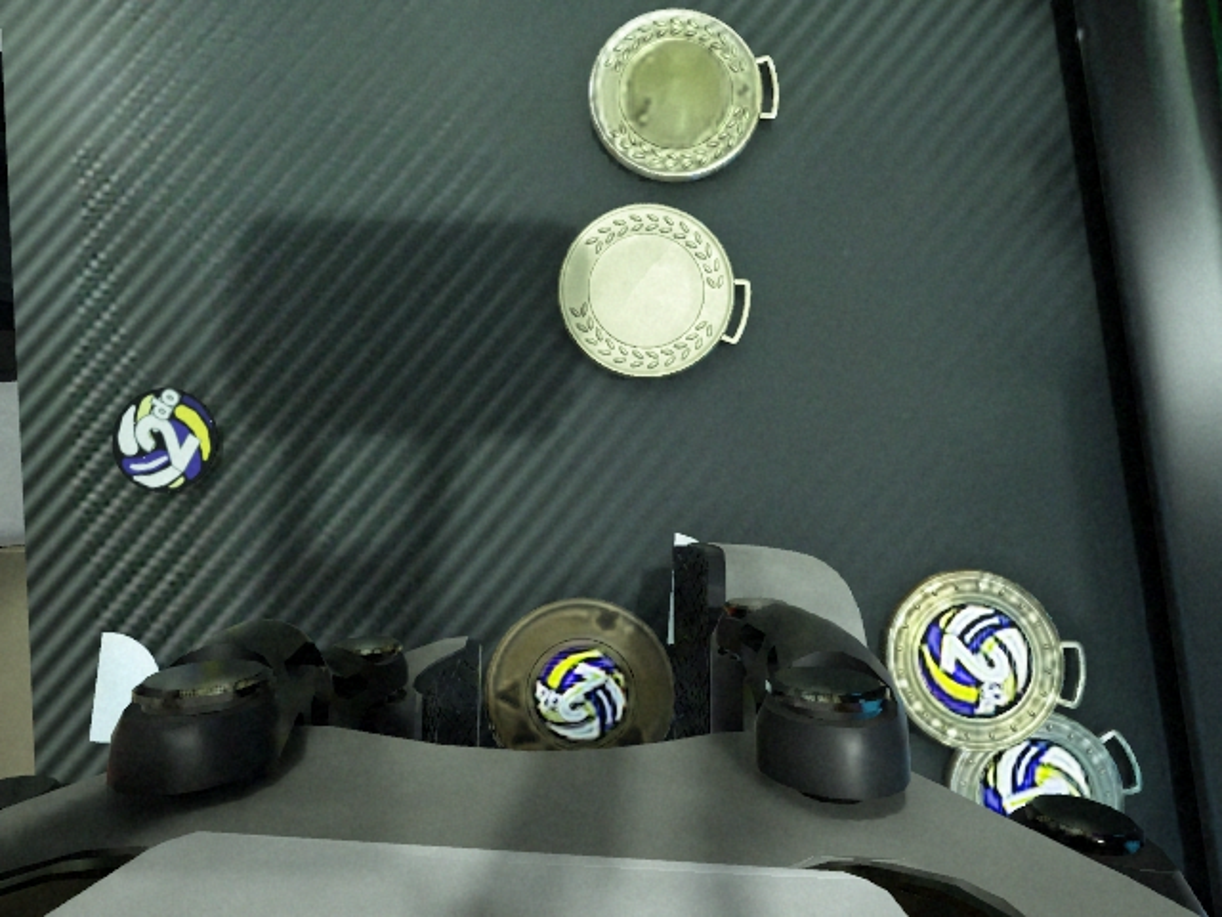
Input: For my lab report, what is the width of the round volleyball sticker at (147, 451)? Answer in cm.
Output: 2.2 cm.
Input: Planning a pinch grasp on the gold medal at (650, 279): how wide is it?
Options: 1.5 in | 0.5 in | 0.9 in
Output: 1.5 in
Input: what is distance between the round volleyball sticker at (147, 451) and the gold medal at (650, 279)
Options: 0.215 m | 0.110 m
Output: 0.110 m
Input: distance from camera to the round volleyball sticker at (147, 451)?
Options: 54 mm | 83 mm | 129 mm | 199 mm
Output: 129 mm
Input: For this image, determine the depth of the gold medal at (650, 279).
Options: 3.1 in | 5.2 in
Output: 5.2 in
